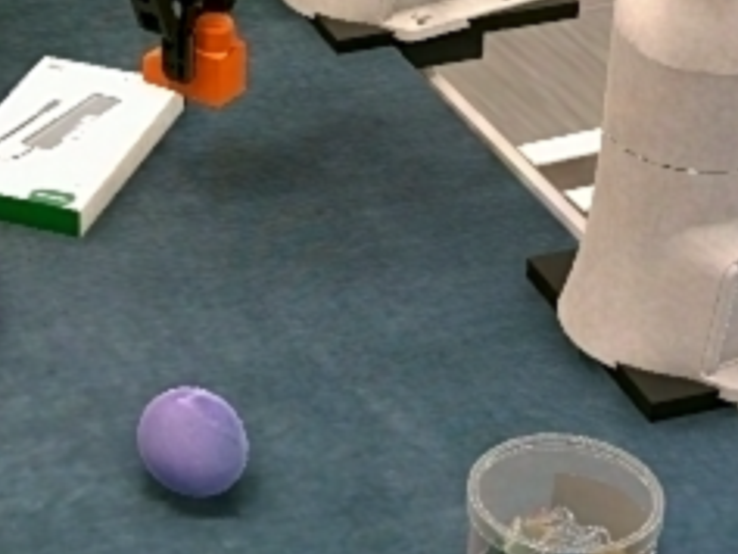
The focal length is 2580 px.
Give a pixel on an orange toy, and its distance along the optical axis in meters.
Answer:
(216, 82), 1.722 meters

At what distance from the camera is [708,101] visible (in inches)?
59.81

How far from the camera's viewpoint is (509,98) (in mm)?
3459

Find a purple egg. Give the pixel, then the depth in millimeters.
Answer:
[194, 449], 1470 millimeters

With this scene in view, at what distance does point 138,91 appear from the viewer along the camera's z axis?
1.865 meters

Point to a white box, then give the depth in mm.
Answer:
(66,141), 1801 mm

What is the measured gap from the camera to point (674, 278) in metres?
1.580

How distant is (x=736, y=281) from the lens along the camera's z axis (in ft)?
5.147

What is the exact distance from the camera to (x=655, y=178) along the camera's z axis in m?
1.556
